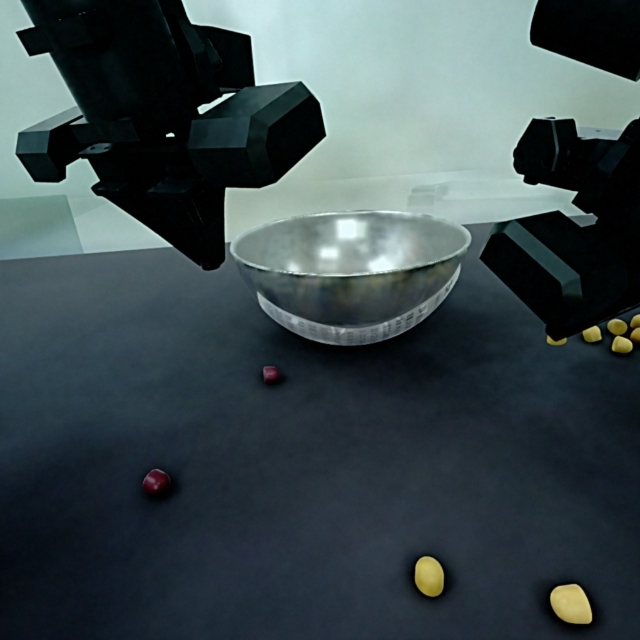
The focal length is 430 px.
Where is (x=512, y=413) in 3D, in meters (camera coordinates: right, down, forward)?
(0.131, 0.064, 0.294)

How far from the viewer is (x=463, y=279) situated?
526 mm

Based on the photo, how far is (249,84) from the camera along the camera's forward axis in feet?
0.867

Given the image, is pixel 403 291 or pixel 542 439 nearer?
pixel 542 439

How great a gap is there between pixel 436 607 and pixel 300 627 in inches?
2.28

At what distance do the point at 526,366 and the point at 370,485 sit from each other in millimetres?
178

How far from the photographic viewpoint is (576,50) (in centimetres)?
21.1

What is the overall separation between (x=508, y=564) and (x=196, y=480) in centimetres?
17.0

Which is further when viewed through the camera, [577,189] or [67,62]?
[577,189]

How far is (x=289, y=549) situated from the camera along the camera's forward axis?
0.211m

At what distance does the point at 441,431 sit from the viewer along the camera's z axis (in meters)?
0.281

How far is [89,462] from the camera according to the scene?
0.275m

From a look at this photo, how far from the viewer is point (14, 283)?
0.618 meters

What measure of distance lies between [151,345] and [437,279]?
27.4 centimetres

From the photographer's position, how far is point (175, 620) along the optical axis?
18.4cm

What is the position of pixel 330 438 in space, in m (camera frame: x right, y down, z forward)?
(0.006, 0.078, 0.282)

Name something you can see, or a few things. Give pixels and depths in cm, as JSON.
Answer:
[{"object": "yellow candy", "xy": [570, 600], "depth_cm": 17.0}, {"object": "red candy", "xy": [158, 482], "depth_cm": 24.2}, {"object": "steel bowl", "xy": [373, 280], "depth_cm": 29.6}]

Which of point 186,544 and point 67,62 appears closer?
point 67,62
